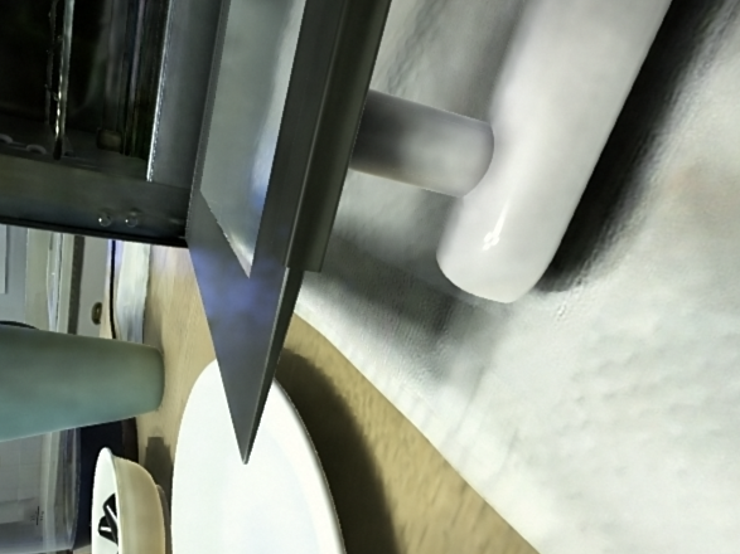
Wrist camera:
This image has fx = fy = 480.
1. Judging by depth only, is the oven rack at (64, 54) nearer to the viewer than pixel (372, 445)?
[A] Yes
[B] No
B
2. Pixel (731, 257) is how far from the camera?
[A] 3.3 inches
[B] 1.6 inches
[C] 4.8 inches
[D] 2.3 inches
A
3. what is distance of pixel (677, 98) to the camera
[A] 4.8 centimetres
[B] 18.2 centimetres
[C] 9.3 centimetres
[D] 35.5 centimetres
C
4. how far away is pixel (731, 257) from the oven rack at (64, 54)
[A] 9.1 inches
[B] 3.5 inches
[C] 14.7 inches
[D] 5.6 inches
A
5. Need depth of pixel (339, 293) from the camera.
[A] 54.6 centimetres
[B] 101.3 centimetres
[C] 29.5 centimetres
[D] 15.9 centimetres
D
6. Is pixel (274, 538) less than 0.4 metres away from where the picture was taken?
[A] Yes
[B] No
A
